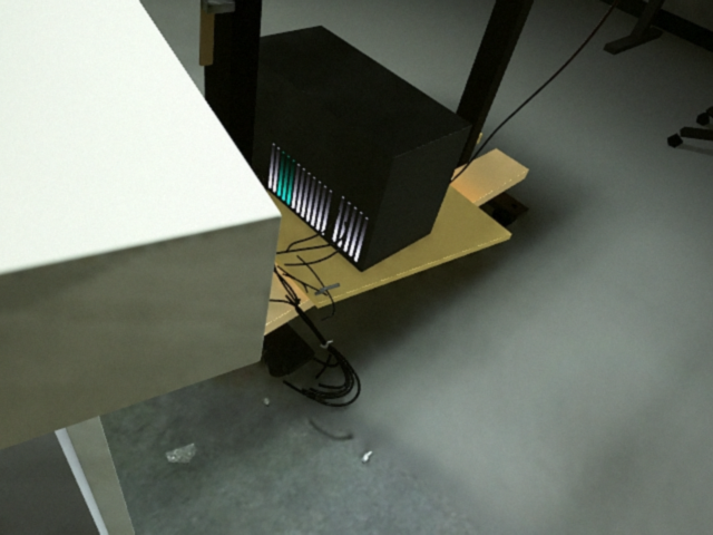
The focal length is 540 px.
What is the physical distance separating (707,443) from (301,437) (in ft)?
3.151

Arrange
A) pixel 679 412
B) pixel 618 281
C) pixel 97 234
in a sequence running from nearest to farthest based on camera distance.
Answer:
pixel 97 234 < pixel 679 412 < pixel 618 281

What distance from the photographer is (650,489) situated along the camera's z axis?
1.162m

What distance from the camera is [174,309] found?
13.2 centimetres

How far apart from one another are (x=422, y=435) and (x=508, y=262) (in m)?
0.655

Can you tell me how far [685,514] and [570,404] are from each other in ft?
0.996

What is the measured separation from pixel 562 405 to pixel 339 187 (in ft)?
2.388

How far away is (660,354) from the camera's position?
4.748 ft

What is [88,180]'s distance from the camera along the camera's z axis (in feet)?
0.401

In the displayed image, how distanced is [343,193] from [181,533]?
2.412 ft

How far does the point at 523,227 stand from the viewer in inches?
67.85

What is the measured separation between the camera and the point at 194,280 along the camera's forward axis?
0.421 feet

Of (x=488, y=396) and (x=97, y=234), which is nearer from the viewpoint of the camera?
(x=97, y=234)

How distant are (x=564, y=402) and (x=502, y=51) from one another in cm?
94.0

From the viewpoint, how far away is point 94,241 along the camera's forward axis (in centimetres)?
11.0

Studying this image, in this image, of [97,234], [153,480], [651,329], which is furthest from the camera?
[651,329]

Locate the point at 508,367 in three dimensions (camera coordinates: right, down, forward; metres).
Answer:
(0.372, 0.244, 1.321)

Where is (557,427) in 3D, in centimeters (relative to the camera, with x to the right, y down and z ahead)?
(45.7, 36.3, 122.7)

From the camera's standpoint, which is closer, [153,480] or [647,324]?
[153,480]

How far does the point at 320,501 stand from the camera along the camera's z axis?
1014 millimetres

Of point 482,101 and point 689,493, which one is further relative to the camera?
point 482,101

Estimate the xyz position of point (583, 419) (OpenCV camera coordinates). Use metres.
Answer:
(0.526, 0.353, 1.256)

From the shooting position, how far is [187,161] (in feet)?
0.441
